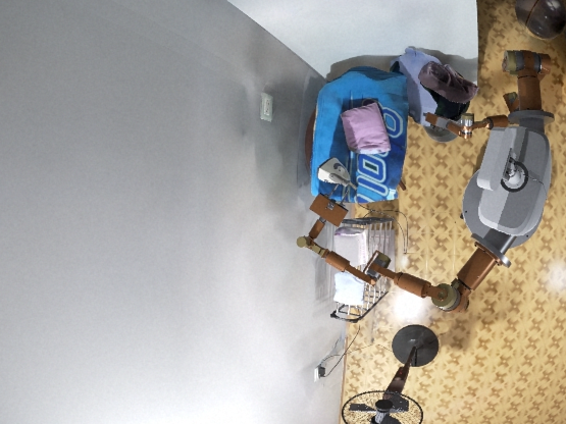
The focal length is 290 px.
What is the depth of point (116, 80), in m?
0.646
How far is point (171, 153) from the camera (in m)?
0.851
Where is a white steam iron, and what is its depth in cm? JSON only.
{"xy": [325, 173], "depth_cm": 118.5}
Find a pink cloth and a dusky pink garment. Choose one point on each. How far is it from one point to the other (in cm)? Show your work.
Pink cloth: pixel (361, 138), depth ≈ 132.4 cm
Dusky pink garment: pixel (459, 86), depth ≈ 133.4 cm
Difference across the image ≈ 62.6 cm
Depth difference = 133.4 − 132.4 = 1.0 cm
Straight-line distance = √(difference across the image² + depth difference²) = √(62.6² + 1.0²) = 62.6 cm
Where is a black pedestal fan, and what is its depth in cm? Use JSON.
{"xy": [423, 343], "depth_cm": 189.4}
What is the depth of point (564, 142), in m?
1.567
